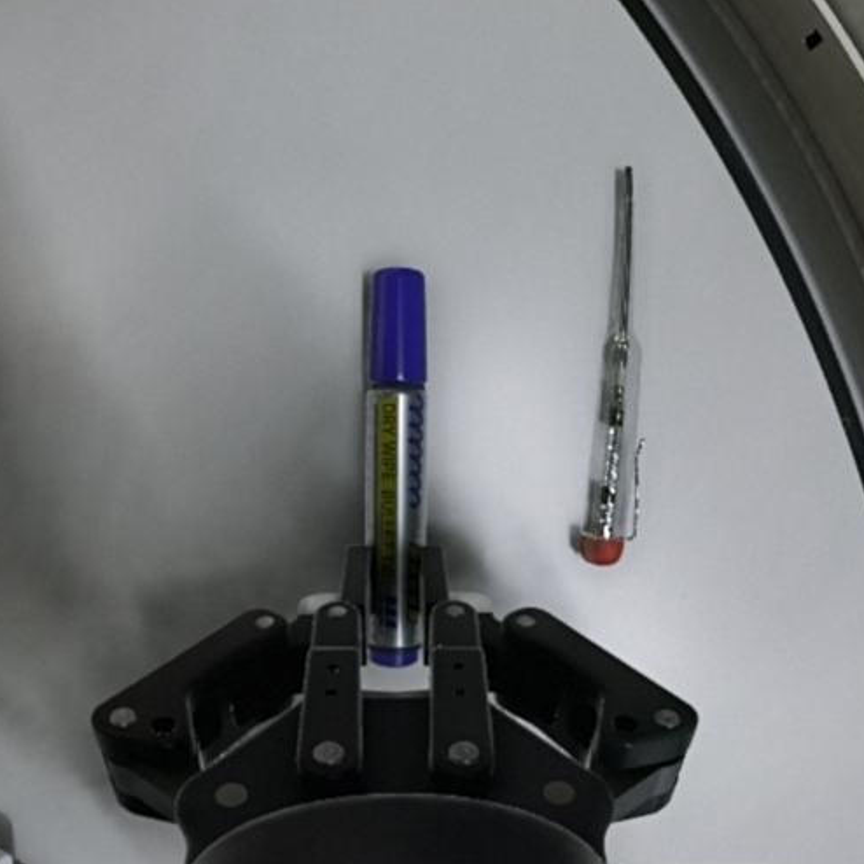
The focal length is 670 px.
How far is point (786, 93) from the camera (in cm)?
29.7
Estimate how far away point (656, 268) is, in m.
0.220
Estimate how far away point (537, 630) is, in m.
0.160
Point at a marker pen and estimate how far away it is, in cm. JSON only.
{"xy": [389, 564], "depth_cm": 20.7}
